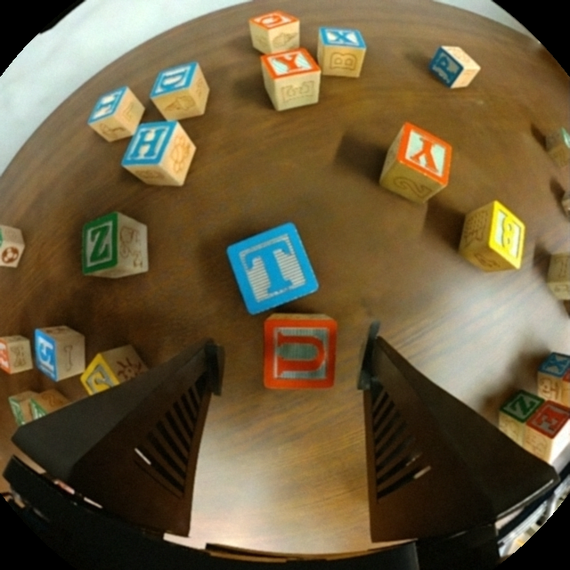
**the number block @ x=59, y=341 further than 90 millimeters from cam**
Yes

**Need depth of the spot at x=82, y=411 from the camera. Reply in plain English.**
The distance from the camera to the spot at x=82, y=411 is 34 millimeters.

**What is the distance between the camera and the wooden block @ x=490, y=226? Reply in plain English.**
In camera coordinates, the wooden block @ x=490, y=226 has a depth of 95 millimeters.

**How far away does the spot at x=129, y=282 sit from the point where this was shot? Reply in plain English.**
The distance from the camera to the spot at x=129, y=282 comes out to 133 millimeters.

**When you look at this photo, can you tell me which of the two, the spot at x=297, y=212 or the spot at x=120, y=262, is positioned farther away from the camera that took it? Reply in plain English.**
Given the spot at x=297, y=212 and the spot at x=120, y=262, the farther one from the lens is the spot at x=297, y=212.

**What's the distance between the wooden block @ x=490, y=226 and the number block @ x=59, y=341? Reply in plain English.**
Between the wooden block @ x=490, y=226 and the number block @ x=59, y=341, the distance is 267 millimeters.

